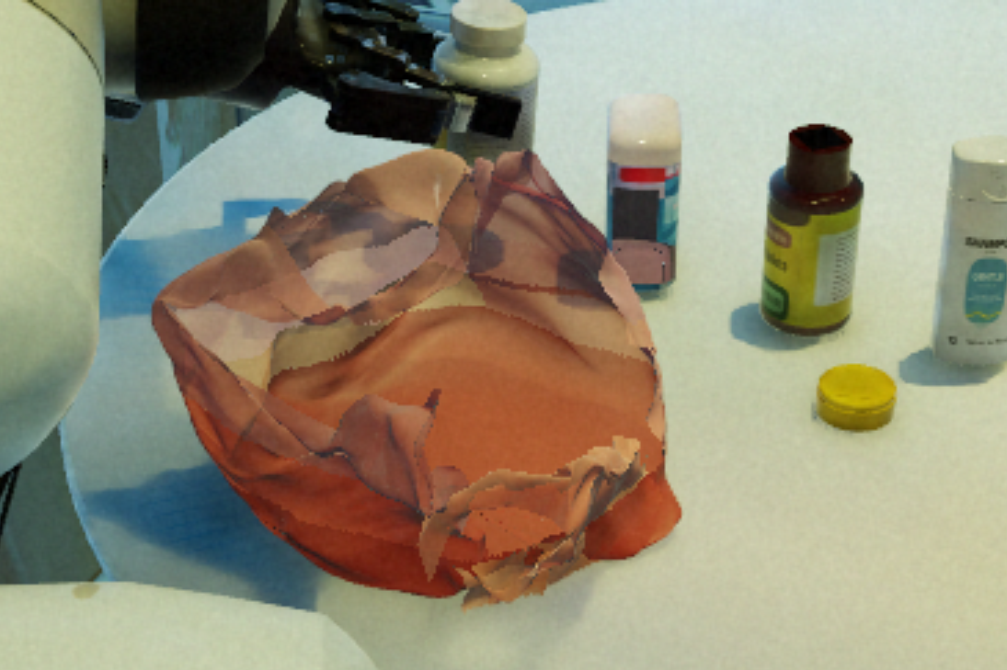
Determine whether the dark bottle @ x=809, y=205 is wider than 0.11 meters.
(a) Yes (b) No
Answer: (b) No
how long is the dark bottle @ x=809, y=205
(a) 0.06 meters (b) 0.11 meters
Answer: (b) 0.11 meters
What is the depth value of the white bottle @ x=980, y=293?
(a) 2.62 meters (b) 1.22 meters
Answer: (b) 1.22 meters
